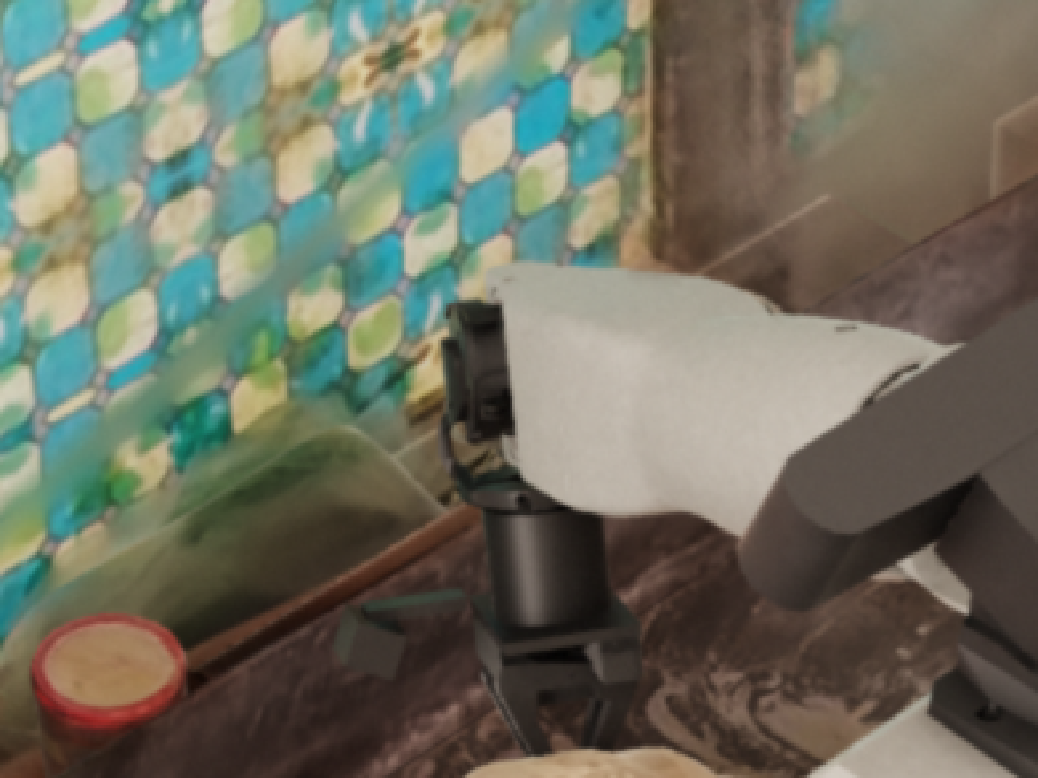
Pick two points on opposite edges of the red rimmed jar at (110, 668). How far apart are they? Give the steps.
Physical size: about 7.4 cm
Opposite edges: (37, 714), (169, 632)
Apparent size = sqrt((169 - 37)^2 + (714 - 632)^2) = 155 px
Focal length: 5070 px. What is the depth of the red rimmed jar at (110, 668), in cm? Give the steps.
Depth = focal length * physical size / apparent size = 5070 * 7.4 / 155 = 242.1 cm
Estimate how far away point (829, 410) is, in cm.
208.9
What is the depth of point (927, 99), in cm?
287.7
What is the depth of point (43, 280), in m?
2.425
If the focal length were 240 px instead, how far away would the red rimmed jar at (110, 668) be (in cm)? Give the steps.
Depth = focal length * physical size / apparent size = 240 * 7.4 / 155 = 11.5 cm
